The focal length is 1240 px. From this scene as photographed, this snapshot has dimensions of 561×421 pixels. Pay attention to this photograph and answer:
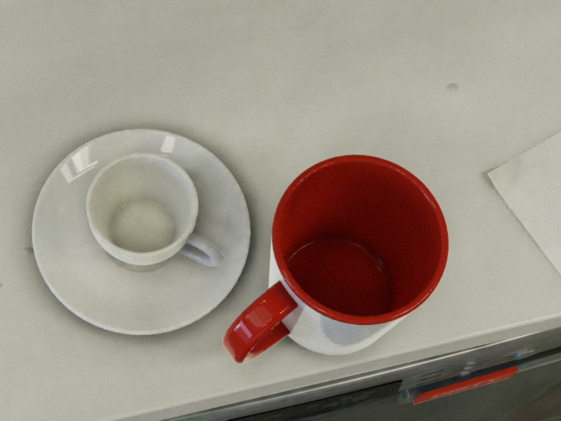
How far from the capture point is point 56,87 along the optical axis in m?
0.775

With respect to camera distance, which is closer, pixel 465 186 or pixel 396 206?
pixel 396 206

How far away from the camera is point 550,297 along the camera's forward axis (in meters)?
0.762

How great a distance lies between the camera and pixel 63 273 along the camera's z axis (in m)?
0.721

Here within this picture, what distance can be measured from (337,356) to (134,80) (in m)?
0.216

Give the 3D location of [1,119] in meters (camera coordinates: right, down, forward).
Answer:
(-0.173, -0.056, 0.764)

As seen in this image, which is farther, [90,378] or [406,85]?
[406,85]

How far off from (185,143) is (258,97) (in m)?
0.065

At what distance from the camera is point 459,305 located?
0.754 metres

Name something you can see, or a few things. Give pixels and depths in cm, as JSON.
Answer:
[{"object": "white red mug", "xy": [335, 213], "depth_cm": 72.3}, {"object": "small white espresso cup", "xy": [125, 218], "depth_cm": 73.8}]

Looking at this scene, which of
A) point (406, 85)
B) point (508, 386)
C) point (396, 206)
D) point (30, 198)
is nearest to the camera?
point (396, 206)

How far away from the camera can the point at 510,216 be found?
777 millimetres

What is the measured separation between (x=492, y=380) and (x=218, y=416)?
24.8 centimetres

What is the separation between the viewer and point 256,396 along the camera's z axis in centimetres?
75.3

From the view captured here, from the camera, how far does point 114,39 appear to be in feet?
2.593

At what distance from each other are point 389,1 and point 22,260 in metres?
0.294

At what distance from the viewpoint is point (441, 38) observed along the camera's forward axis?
0.815 m

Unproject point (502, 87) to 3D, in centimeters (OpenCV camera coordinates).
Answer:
(14.5, -8.0, 80.7)
